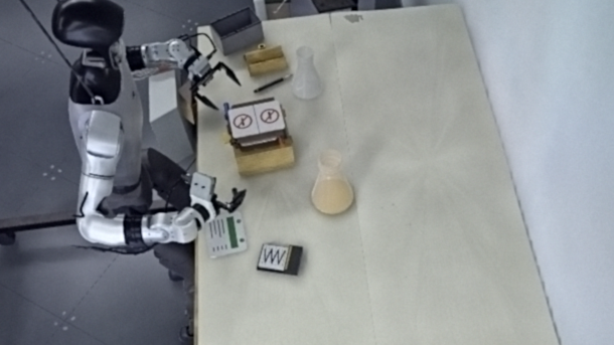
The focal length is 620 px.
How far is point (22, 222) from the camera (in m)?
2.343
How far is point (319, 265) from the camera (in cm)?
147.3
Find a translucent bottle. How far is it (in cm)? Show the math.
Pixel: (305, 70)
Opposite edges: (307, 46), (307, 98)
Apparent span = 98 − 46 = 52 px
Actual span ≈ 13.7 cm
Distance = focal length × actual span / apparent span = 620 × 13.7 / 52 = 163.3 cm
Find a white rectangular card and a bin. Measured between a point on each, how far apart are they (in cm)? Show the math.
White rectangular card: pixel (227, 240), depth ≈ 150.9 cm
Bin: pixel (228, 39), depth ≈ 177.1 cm
Difference in the image plane ≈ 58.5 cm
Depth difference = 177.1 − 150.9 = 26.2 cm
Total distance = √(difference in the image plane² + depth difference²) = √(58.5² + 26.2²) = 64.1 cm
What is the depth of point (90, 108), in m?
1.314
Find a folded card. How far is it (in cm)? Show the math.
Pixel: (268, 115)
Opposite edges: (230, 124), (281, 114)
Apparent span = √((281 − 230)² + (124 − 114)²) = 52 px
Actual span ≈ 12.8 cm
Distance = focal length × actual span / apparent span = 620 × 12.8 / 52 = 152.6 cm
